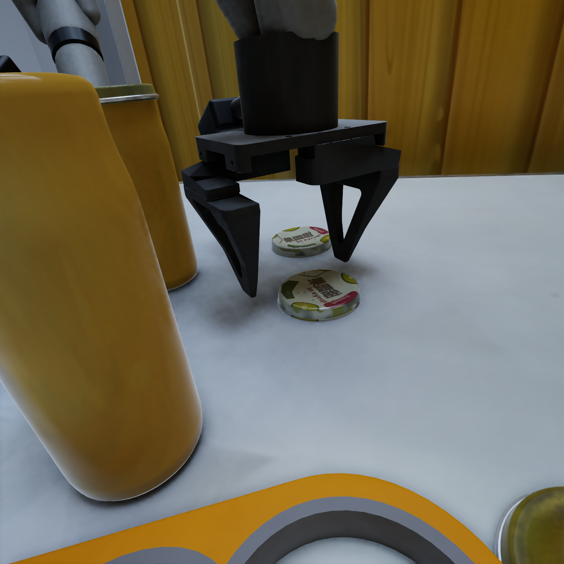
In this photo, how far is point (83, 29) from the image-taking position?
1.531ft

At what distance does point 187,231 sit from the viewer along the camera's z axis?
27.0 cm

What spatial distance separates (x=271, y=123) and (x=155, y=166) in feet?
0.310

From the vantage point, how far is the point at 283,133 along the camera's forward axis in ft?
0.604

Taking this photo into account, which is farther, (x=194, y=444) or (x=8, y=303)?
(x=194, y=444)

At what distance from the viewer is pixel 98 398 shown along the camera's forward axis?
104 mm

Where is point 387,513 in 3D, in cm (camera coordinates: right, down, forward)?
(3.2, 7.0, 10.3)

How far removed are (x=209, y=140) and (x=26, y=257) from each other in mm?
132

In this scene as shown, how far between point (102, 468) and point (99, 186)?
9.3cm

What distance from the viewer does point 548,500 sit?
0.356 ft

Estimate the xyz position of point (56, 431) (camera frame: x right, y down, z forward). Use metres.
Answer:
(-0.070, 0.047, 0.107)

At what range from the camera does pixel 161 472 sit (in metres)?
0.128

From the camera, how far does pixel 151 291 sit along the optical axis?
11.0 cm

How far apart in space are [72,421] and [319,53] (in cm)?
18.8

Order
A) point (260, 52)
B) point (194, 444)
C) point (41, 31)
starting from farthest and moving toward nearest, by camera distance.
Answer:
1. point (41, 31)
2. point (260, 52)
3. point (194, 444)

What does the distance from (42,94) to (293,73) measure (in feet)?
0.416

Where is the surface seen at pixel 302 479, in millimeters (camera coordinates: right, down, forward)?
(7, 66, 115)

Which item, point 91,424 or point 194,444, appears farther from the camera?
point 194,444

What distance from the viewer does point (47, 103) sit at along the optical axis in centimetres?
7.7

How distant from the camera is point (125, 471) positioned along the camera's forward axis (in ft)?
0.392

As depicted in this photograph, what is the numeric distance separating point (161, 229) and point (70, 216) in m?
0.170

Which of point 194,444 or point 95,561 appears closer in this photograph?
point 95,561

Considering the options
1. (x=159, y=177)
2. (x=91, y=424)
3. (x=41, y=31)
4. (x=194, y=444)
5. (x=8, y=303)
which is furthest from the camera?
(x=41, y=31)
